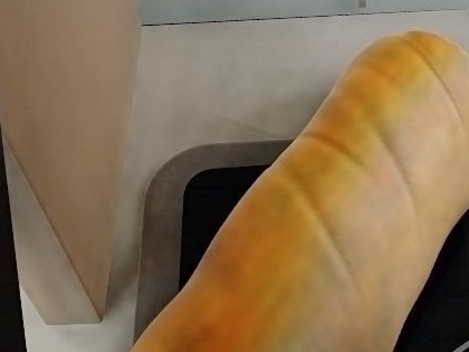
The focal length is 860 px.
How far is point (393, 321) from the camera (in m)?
0.128
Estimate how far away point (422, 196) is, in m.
0.135
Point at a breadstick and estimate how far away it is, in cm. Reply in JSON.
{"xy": [305, 350], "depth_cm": 11.6}
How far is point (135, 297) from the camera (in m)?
0.154
